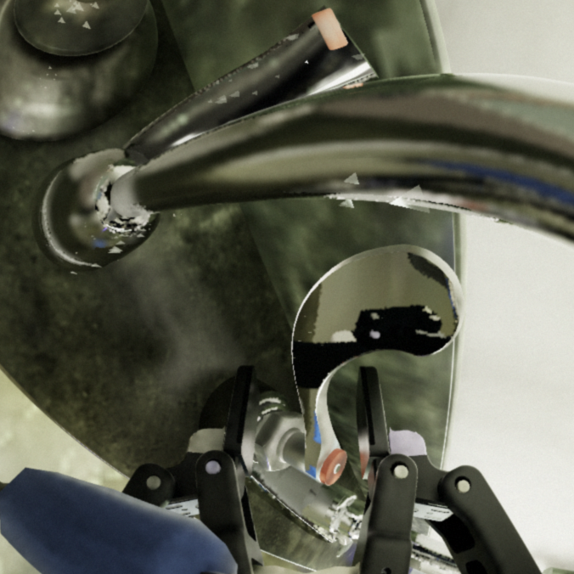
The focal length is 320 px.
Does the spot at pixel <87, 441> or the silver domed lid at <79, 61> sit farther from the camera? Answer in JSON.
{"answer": "spot at pixel <87, 441>"}

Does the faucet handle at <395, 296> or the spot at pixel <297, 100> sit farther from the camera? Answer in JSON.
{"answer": "faucet handle at <395, 296>"}

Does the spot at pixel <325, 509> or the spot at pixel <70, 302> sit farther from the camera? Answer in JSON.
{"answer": "spot at pixel <325, 509>"}

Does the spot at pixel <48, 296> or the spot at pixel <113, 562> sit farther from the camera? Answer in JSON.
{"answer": "spot at pixel <48, 296>"}

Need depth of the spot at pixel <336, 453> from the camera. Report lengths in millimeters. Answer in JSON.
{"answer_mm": 125}

